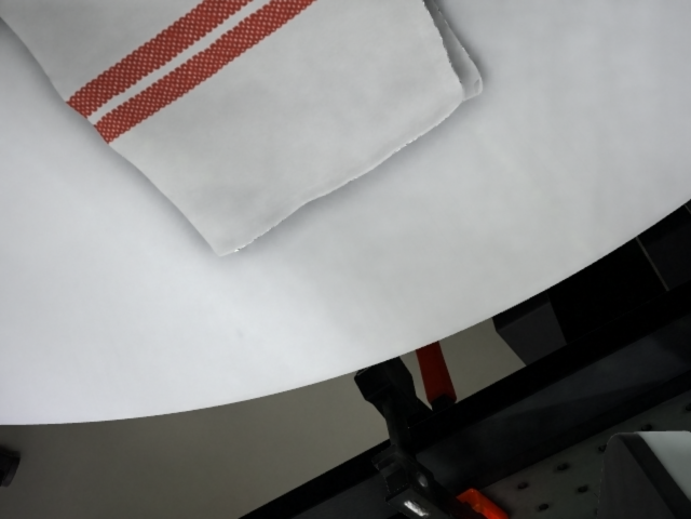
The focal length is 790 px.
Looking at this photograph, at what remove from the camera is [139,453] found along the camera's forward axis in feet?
5.104

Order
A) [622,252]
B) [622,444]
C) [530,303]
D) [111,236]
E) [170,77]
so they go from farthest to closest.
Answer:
[530,303], [622,252], [111,236], [170,77], [622,444]

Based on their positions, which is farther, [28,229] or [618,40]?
[28,229]

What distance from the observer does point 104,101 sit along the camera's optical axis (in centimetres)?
31.5

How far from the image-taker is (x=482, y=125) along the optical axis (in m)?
0.336

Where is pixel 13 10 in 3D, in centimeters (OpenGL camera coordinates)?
(-12.4, 9.3, -29.4)

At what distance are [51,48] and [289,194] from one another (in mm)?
110

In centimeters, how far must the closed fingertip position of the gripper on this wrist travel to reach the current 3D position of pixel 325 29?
24.9

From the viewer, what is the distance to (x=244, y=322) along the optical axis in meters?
0.395

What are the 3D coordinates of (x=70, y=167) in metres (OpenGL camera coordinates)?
(-0.118, 0.040, -0.339)

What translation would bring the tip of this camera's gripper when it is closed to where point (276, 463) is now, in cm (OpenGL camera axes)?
(-13.0, -38.9, -151.1)

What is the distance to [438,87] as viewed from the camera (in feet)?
1.017

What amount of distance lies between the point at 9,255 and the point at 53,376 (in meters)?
0.078

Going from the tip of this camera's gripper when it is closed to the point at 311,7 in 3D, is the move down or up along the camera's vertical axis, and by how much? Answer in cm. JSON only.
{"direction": "up", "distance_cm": 11.7}

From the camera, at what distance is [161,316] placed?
39.0cm

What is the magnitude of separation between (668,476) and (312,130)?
10.79 inches

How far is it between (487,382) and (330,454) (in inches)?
13.88

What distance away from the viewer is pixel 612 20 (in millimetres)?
311

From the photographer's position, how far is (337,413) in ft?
4.962

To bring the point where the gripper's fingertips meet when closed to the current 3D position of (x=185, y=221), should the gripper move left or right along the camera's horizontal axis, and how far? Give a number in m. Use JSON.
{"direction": "left", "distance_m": 0.064}

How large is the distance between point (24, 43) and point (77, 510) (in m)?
1.546

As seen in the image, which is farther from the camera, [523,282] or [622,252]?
[622,252]

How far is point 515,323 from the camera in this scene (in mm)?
1166

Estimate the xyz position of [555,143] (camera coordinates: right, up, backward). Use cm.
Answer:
(9.1, 5.0, -34.3)

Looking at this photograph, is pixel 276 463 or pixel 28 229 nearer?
pixel 28 229

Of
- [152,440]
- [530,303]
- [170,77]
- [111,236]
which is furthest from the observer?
[152,440]

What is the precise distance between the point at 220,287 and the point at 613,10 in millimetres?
212
